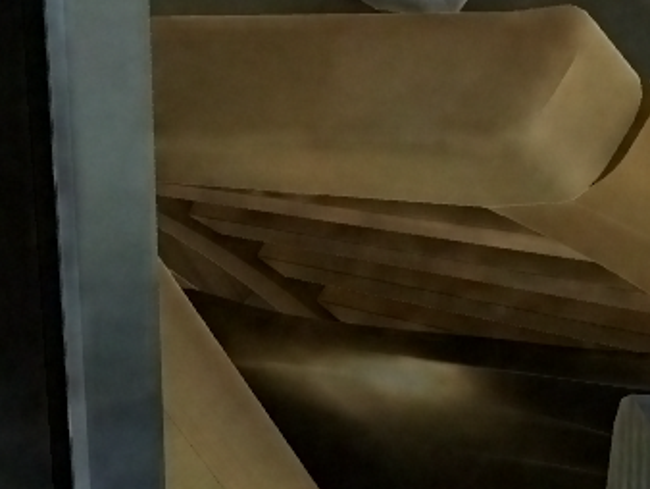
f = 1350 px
1. How much is the distance from the spot at (166,185) to the spot at (266,322)?
(1) 113 mm
(2) 68 mm
(2)
2. How far back from the lens is the spot at (466,170)?
(1) 447 mm
(2) 185 mm
(3) 287 mm
(4) 695 mm
(3)
3. The spot at (587,403): more than 670 mm from the lens or not?
(1) No
(2) Yes
(1)
4. How far does the spot at (108,345) lie from the point of view of this shot?
(1) 99 mm
(2) 336 mm
(3) 183 mm
(4) 54 mm
(4)
5. How far back from the lens is the spot at (166,185)?
(1) 539 mm
(2) 951 mm
(1)
6. distance from camera to the spot at (547,260)?
(1) 449 mm
(2) 764 mm
(3) 155 mm
(4) 263 mm
(1)
